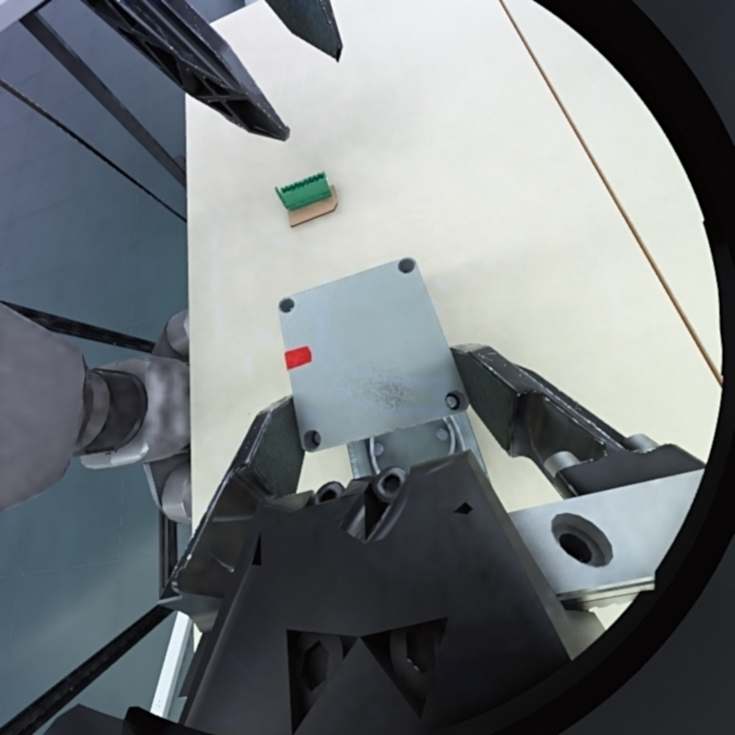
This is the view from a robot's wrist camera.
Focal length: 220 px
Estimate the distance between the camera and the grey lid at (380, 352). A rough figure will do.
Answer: 10cm
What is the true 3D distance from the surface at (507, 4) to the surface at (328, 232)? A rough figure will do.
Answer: 32cm
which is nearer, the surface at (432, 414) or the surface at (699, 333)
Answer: The surface at (432, 414)
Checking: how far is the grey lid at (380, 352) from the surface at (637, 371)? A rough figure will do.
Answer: 19cm
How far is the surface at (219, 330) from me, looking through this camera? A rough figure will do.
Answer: 22cm
